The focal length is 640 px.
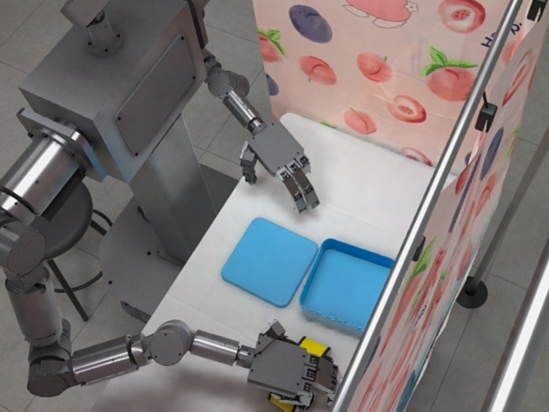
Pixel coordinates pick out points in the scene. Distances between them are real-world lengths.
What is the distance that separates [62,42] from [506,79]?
2.941ft

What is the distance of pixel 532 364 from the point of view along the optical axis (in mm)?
383

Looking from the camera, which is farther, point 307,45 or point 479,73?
point 307,45

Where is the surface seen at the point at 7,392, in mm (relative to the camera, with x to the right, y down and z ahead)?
(-924, 644, 2222)

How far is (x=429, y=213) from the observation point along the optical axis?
441mm

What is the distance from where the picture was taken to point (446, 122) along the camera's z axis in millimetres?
1488

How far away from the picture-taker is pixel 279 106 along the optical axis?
71.06 inches

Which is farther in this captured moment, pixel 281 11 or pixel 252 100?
pixel 252 100

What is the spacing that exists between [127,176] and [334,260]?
544 mm

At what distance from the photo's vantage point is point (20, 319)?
1176 mm

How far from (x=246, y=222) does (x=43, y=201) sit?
584mm

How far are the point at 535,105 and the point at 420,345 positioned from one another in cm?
171.2

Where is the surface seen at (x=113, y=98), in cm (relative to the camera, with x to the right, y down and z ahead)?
(-29.0, -19.3, 115.1)

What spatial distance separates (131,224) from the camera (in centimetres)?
203.2

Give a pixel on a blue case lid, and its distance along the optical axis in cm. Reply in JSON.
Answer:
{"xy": [282, 259], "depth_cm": 155.2}

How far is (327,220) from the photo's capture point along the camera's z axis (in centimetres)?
160.9

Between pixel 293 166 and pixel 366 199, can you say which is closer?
pixel 293 166

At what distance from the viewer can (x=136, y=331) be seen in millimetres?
2289
